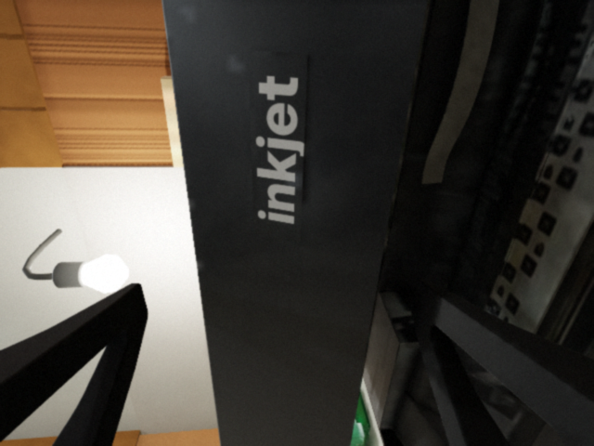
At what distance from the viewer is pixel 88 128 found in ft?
1.887

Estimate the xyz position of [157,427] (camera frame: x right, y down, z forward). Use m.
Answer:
(-0.379, 0.555, 0.942)

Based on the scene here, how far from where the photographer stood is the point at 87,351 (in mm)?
81

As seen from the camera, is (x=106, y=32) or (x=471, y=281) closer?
(x=471, y=281)

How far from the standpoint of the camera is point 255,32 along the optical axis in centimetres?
7.3

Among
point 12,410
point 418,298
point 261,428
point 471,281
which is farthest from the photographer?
point 471,281

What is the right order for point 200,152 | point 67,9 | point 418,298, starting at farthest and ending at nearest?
point 67,9 > point 418,298 > point 200,152

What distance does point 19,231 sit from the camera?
0.642 metres

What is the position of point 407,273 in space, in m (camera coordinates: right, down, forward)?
(0.075, 0.034, 0.234)

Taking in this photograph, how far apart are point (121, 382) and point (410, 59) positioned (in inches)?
4.27

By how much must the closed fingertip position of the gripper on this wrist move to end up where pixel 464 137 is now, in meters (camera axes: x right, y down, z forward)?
(0.096, -0.071, 0.074)

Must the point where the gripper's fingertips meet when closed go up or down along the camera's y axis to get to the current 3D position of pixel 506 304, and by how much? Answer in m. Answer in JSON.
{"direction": "down", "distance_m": 0.019}

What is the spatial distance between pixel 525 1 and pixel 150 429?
1142 millimetres

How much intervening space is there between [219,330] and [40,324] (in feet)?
2.740

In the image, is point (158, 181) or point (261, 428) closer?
point (261, 428)

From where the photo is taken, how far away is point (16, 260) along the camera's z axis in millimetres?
669

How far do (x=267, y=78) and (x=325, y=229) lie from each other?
0.127 feet

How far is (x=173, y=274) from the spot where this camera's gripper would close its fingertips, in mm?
655

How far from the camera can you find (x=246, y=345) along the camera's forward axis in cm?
12.0

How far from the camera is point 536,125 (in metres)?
0.161

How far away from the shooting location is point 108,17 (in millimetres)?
506

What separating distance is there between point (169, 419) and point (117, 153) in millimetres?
726

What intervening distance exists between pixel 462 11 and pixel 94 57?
0.555 m

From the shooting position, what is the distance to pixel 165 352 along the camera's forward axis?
0.816 m

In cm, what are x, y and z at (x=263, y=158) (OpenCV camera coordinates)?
(-0.8, -1.6, 8.6)

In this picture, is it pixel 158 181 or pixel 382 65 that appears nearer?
pixel 382 65

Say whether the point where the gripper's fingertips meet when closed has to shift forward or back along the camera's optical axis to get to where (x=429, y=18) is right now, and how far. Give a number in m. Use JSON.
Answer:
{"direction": "forward", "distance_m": 0.045}
